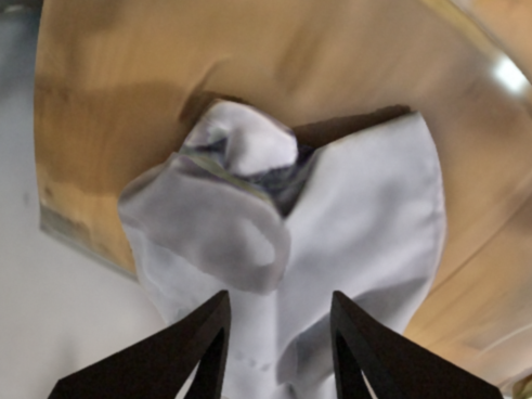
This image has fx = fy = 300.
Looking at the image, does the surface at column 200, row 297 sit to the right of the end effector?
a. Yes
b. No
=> b.
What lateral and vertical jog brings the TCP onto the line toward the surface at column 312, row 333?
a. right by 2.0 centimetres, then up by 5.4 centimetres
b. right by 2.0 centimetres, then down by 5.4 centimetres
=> b.
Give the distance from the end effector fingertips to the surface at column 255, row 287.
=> 2.0 centimetres.
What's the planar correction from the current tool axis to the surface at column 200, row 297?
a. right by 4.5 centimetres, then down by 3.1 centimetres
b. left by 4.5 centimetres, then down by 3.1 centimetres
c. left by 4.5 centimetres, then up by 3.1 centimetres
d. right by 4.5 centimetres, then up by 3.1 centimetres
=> b.
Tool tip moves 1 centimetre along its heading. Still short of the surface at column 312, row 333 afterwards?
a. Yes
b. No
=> a.
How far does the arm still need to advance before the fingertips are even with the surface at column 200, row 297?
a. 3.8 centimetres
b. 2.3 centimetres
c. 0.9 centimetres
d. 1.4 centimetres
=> a.
